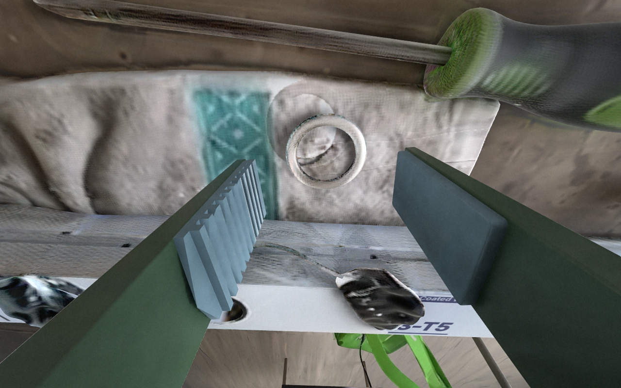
Which way, and how far, should the hand shift sideways to be centered on the surface at <123, 235>? Roughly is fine. 4 inches left
Alignment to the surface at <618, 232>, two components please: lateral and vertical. Roughly is fine. 8 inches right / 2 inches down
What's the straight-line gap from fingertip to the silver white ring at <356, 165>? Roughly is fine. 1 inch
I need to center on the surface at <297, 8>. Shift left or right? left
